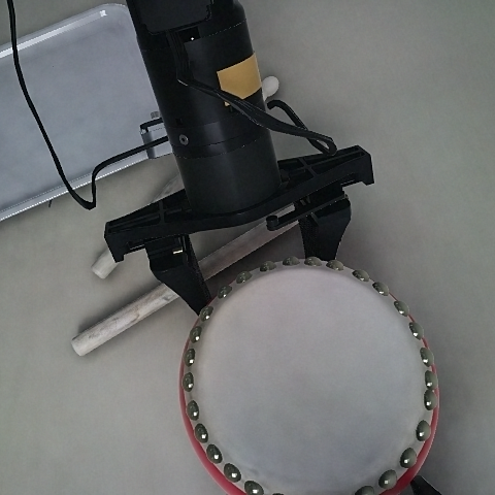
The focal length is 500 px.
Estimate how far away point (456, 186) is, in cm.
38.2
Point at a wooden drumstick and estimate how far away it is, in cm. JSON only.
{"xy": [126, 315], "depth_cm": 35.9}
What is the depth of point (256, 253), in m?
0.382
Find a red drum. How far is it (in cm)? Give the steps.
Pixel: (320, 385)
Edge pixels: (179, 375), (437, 375)
Apparent size = 437 - 179 = 258 px
Physical size: about 12.2 cm
Distance = focal length * physical size / apparent size = 500 * 12.2 / 258 = 23.6 cm
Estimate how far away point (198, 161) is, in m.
0.267
